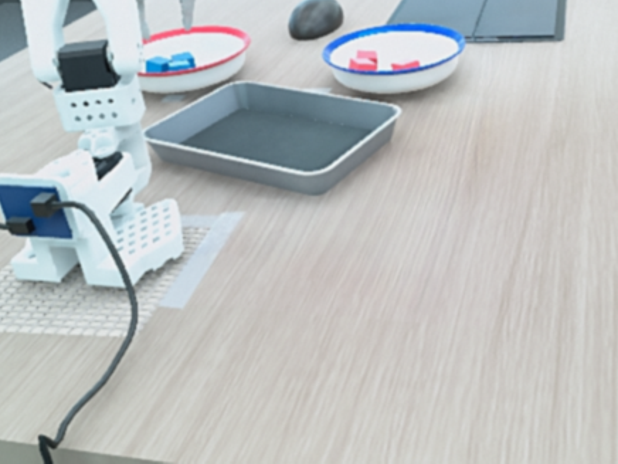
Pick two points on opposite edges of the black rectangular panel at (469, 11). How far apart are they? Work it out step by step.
Physical size ~ 21.3 cm
Edges: (392, 13), (565, 10)
Apparent size = sqrt((565 - 392)**2 + (13 - 10)**2) = 173 px
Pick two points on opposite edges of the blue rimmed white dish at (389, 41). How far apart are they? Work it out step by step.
Physical size ~ 13.2 cm
Edges: (323, 58), (457, 58)
Apparent size = 457 - 323 = 134 px
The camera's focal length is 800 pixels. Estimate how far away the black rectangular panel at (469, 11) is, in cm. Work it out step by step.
Depth = focal length * physical size / apparent size = 800 * 21.3 / 173 = 98.5 cm
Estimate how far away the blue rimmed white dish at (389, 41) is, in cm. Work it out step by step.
Depth = focal length * physical size / apparent size = 800 * 13.2 / 134 = 78.8 cm
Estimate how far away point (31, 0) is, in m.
0.516
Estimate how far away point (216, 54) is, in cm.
88.7
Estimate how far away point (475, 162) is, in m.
0.636
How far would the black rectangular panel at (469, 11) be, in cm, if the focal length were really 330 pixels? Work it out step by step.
Depth = focal length * physical size / apparent size = 330 * 21.3 / 173 = 40.6 cm
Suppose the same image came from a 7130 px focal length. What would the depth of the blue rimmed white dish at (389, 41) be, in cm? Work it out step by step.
Depth = focal length * physical size / apparent size = 7130 * 13.2 / 134 = 702.4 cm
